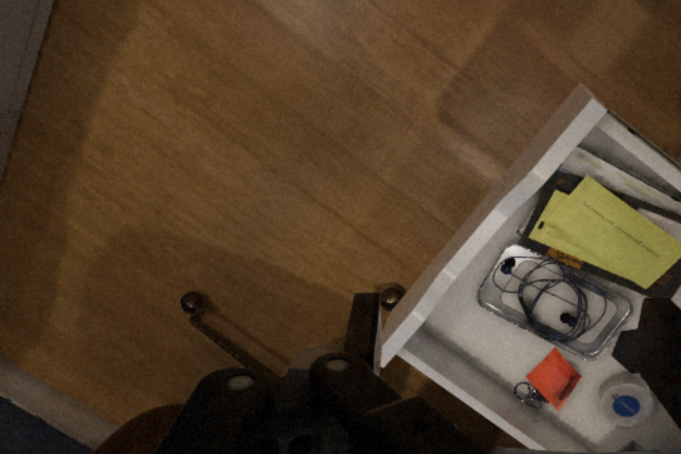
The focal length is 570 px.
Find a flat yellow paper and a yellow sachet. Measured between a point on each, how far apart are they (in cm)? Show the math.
Flat yellow paper: at (583, 209), depth ~ 55.0 cm
Yellow sachet: at (540, 233), depth ~ 57.5 cm
Gap in the image plane ~ 4.1 cm
Depth gap = 57.5 - 55.0 = 2.5 cm
Total distance = sqrt(gap in the image plane**2 + depth gap**2) = sqrt(4.1**2 + 2.5**2) = 4.8 cm
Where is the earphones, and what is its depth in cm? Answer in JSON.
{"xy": [573, 320], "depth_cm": 61.3}
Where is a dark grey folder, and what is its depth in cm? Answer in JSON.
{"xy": [559, 181], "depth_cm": 55.4}
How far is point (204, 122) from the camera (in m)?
1.259
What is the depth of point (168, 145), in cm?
129.8
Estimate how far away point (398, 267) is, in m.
1.318
